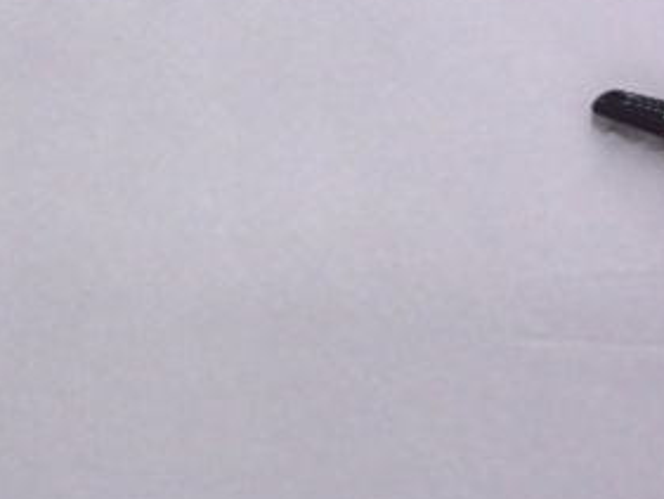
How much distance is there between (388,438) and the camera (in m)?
0.218

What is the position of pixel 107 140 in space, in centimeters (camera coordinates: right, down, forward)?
(-4.4, -2.1, 24.1)

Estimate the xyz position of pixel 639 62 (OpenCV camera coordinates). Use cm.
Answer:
(6.0, -3.7, 24.8)

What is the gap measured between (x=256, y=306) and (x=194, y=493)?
3.6cm

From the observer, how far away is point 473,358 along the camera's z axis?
22.4cm

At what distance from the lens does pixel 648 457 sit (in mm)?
217

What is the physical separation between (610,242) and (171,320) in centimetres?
8.2

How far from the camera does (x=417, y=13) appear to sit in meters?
0.253

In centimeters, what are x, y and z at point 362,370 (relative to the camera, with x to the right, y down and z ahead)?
(0.5, 2.1, 22.3)

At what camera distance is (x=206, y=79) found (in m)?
0.246

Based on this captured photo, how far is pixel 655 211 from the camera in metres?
0.236

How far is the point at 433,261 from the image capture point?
0.231 m

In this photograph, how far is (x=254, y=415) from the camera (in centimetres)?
21.9

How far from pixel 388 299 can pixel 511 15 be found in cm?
6.6

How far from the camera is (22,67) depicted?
0.247 meters
